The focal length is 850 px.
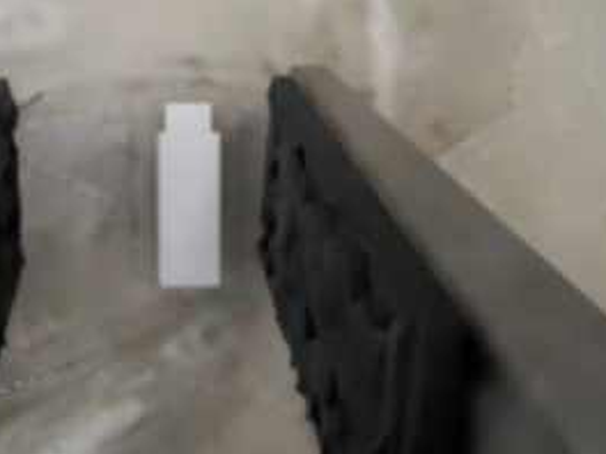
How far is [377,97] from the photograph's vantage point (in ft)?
0.379

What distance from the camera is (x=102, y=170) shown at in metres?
0.109

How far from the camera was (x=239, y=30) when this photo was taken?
111 mm

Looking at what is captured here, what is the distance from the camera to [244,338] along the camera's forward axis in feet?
0.381

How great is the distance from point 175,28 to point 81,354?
0.148ft

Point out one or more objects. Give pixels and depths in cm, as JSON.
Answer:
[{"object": "loose white block", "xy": [184, 136], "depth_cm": 10.1}]

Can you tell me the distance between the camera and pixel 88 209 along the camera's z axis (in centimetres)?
11.0

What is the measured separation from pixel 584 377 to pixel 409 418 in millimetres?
11

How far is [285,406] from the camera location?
0.389 ft

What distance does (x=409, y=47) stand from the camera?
0.115 metres

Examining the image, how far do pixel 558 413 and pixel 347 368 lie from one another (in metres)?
0.022

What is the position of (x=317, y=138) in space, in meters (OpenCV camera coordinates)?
(0.001, -0.007, 0.070)

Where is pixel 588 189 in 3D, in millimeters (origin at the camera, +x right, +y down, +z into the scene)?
(38, -5, 123)

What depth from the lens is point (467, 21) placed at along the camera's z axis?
0.382ft
